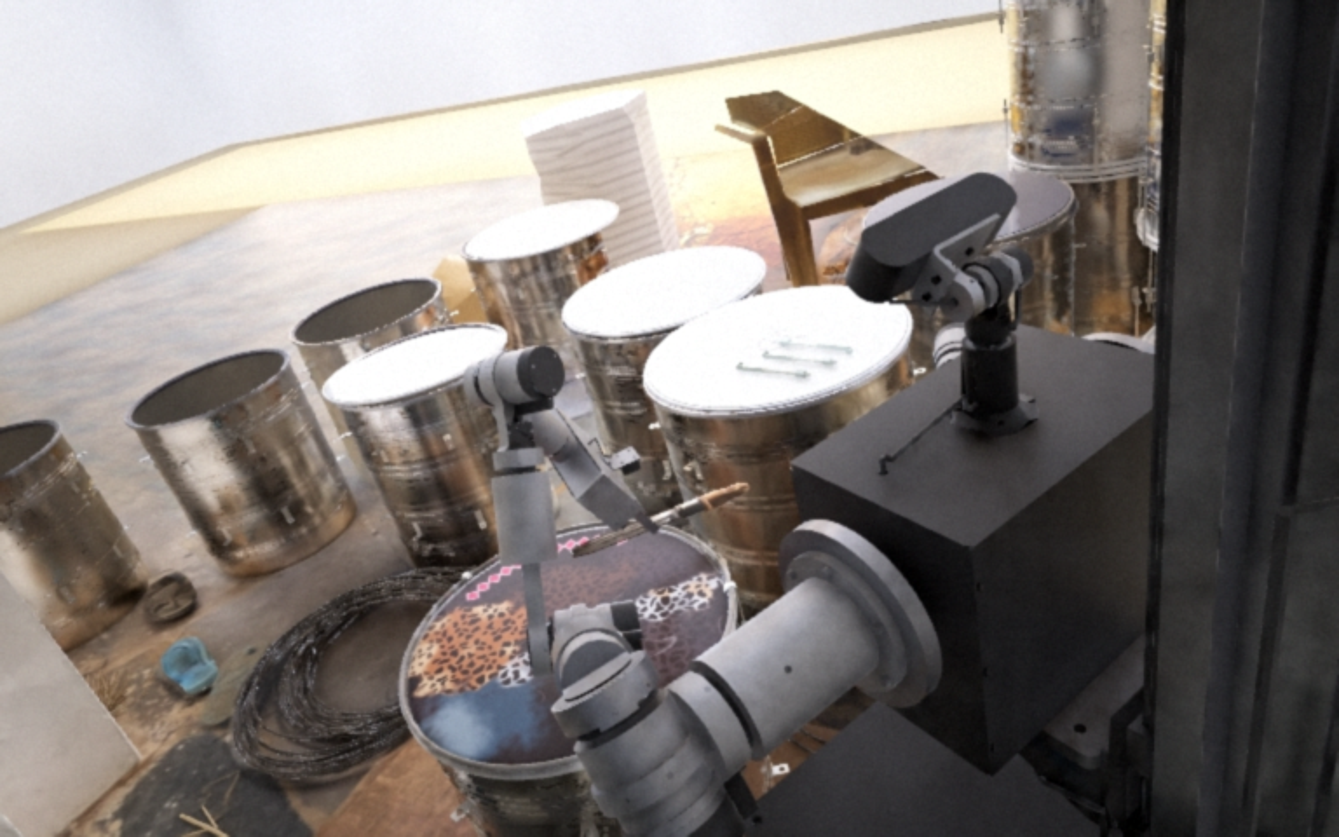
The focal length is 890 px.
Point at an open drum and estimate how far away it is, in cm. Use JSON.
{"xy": [248, 496], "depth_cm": 213.6}
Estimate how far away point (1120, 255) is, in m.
2.120
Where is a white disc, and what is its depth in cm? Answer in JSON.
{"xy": [696, 351], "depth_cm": 162.7}
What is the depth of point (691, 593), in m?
1.083
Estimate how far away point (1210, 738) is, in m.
0.602
